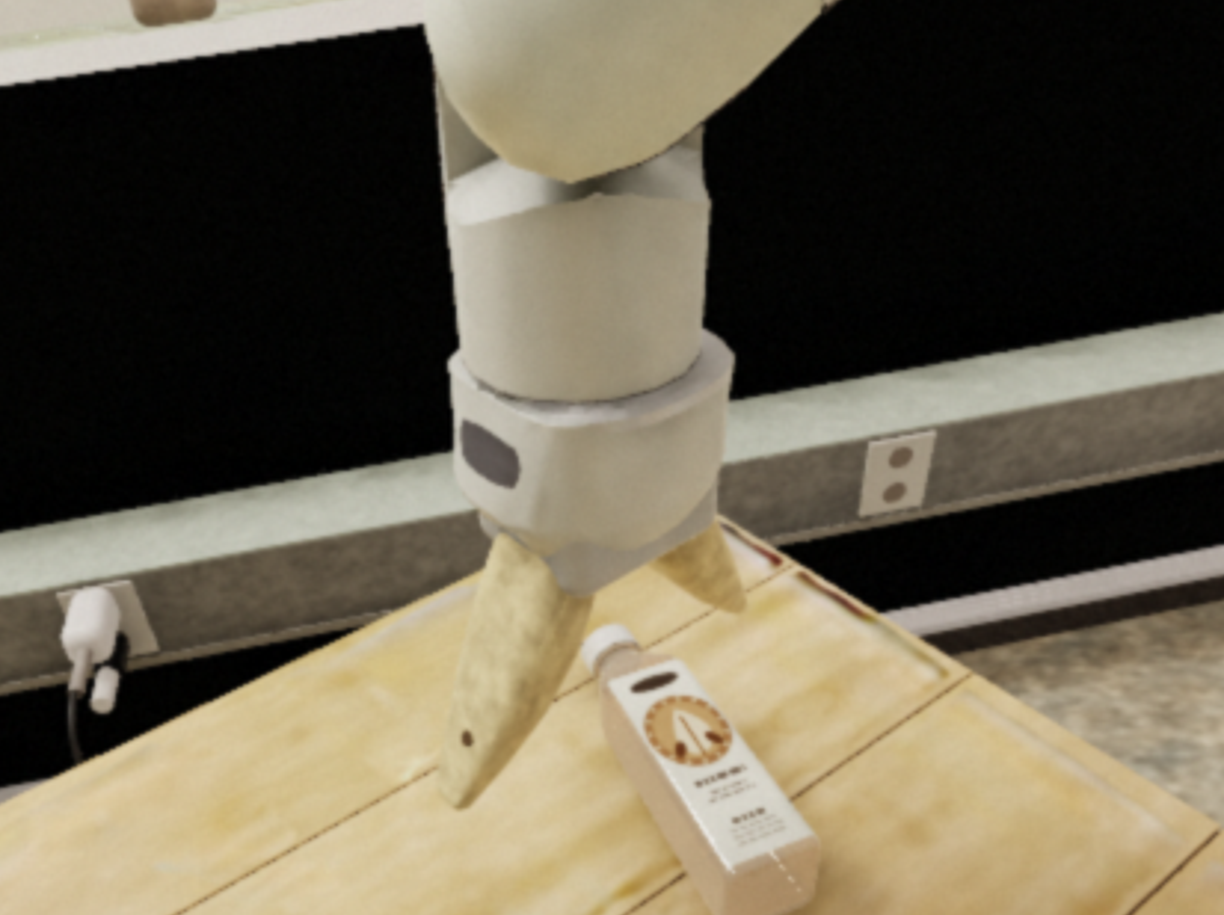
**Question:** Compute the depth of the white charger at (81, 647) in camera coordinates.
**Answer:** The camera is 827 mm from the white charger at (81, 647).

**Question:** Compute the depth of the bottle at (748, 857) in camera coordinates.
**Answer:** The camera is 479 mm from the bottle at (748, 857).

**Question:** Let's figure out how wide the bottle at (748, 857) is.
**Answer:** roughly 70 mm

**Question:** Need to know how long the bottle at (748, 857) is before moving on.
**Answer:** Roughly 187 mm at its longest.

